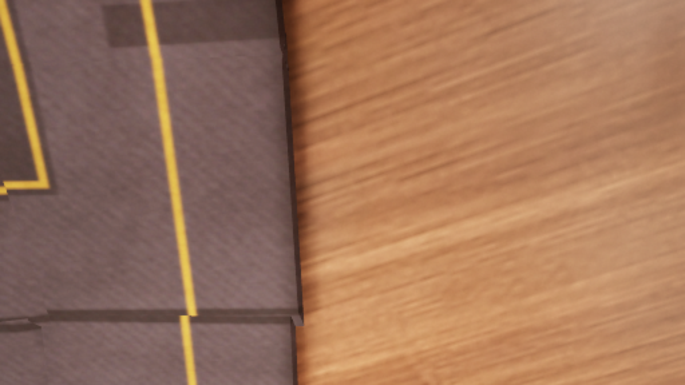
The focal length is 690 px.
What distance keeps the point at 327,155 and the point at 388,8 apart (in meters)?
0.039

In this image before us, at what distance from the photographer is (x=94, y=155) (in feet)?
0.559

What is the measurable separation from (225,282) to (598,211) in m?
0.099

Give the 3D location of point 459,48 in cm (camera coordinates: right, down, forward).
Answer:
(2.7, -3.4, 16.2)

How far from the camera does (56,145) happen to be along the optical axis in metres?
0.170

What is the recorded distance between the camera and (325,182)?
6.97 inches

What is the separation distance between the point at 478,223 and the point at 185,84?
0.082 metres

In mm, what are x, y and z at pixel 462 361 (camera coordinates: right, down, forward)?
(34, 49, 199)

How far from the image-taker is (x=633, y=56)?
0.529 feet

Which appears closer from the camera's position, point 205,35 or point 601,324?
point 205,35

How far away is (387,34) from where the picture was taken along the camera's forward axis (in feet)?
0.528

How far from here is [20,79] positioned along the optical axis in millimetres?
163

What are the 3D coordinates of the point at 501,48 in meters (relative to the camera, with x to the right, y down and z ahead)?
(0.037, -0.034, 0.161)

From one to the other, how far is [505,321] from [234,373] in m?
0.078

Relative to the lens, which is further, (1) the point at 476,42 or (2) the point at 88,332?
(2) the point at 88,332

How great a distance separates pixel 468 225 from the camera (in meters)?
0.181

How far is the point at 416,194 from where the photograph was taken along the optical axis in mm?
178

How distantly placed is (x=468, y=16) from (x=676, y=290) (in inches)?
3.75

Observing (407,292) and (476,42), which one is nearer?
(476,42)

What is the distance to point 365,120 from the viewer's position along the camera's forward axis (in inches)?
6.69

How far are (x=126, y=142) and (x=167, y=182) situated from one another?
1.4 cm
